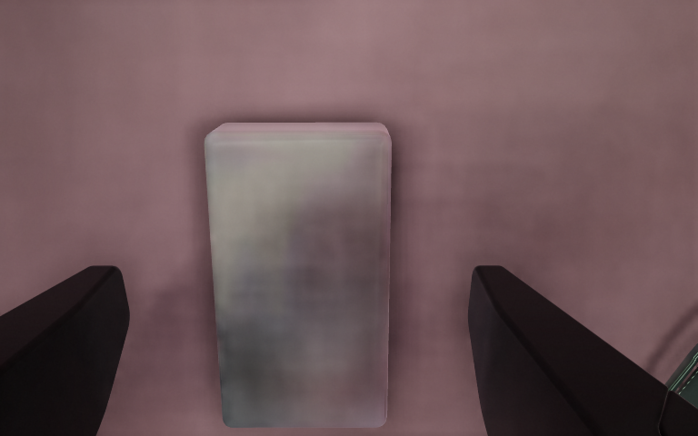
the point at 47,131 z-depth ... 11 centimeters
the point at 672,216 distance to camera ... 12 centimeters
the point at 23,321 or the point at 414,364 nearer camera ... the point at 23,321
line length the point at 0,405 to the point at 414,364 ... 8 centimeters
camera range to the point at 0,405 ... 6 centimeters
